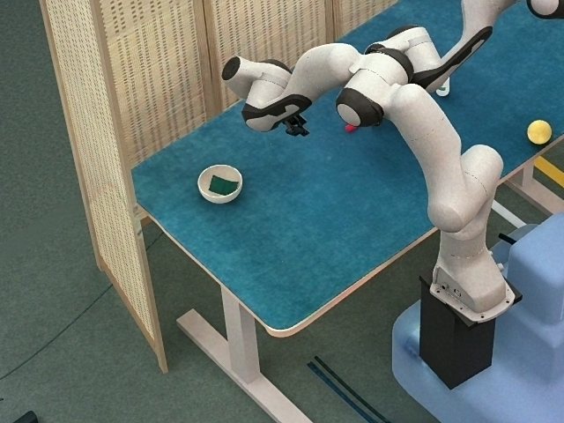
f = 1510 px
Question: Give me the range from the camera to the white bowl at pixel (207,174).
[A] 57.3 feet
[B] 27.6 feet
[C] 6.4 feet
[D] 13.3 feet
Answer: D

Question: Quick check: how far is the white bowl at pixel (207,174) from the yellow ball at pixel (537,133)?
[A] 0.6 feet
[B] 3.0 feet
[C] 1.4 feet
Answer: B

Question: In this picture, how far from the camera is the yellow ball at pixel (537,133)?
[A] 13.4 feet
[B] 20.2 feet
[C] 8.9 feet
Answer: A

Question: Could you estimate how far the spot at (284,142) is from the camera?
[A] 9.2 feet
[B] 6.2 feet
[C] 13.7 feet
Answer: C

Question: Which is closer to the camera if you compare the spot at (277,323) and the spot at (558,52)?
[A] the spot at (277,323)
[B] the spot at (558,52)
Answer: A

